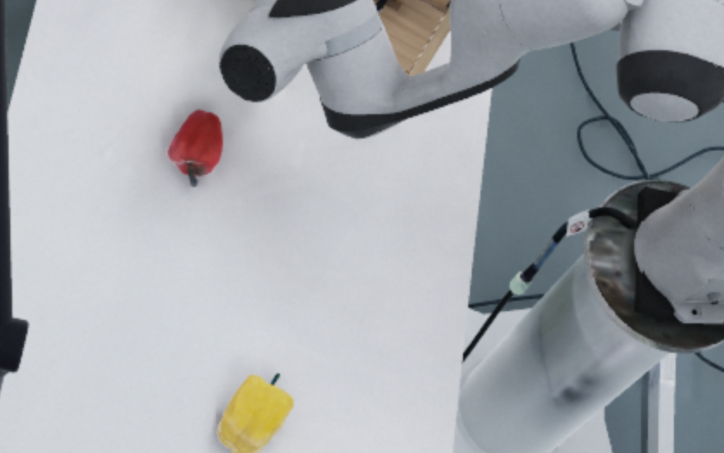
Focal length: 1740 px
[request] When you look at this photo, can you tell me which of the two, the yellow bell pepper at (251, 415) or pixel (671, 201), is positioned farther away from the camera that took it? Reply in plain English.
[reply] I think pixel (671, 201).
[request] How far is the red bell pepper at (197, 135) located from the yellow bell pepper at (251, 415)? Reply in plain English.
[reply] They're about 1.2 feet apart.
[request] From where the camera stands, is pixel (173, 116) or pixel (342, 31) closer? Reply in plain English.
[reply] Should be pixel (342, 31).
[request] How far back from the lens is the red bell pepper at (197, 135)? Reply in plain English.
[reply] Looks like 6.9 feet.
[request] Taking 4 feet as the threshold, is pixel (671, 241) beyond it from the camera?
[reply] yes
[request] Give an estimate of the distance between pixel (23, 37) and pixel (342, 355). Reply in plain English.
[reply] approx 3.8 feet
